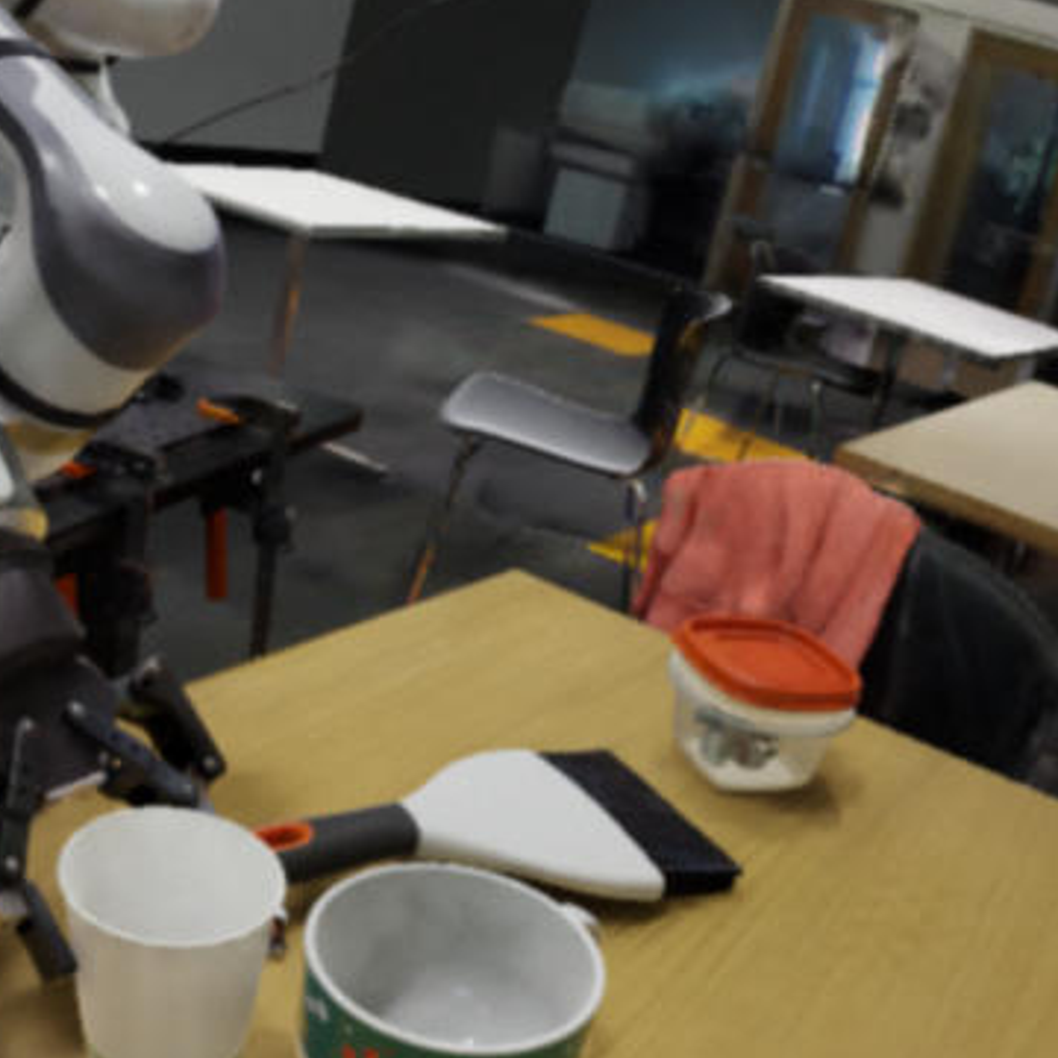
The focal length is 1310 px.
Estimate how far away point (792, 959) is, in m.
0.692
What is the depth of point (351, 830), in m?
0.633
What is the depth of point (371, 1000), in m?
0.544
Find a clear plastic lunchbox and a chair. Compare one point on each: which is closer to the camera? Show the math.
Clear plastic lunchbox: pixel (718, 753), depth ≈ 83.8 cm
Chair: pixel (662, 421), depth ≈ 241.6 cm
Depths: 83.8 < 241.6
Answer: clear plastic lunchbox
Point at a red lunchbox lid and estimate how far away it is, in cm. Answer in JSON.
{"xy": [774, 659], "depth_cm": 87.5}
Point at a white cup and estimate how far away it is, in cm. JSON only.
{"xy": [192, 1003], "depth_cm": 43.6}
